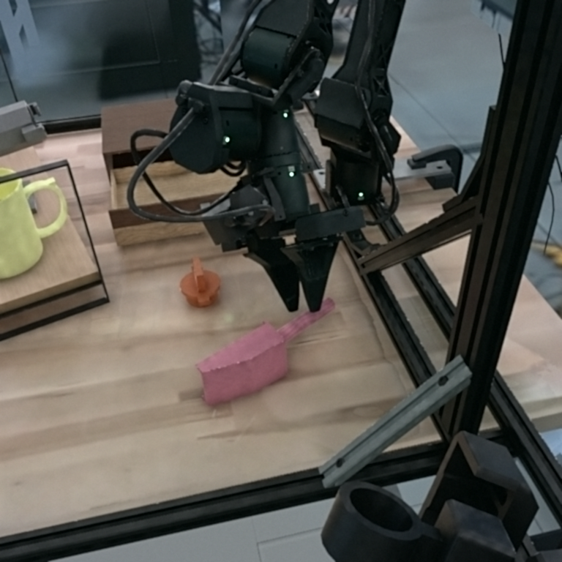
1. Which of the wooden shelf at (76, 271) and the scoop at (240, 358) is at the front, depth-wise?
The scoop
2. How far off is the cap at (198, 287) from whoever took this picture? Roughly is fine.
Roughly 65 centimetres
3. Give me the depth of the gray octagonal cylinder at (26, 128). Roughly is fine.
Roughly 70 centimetres
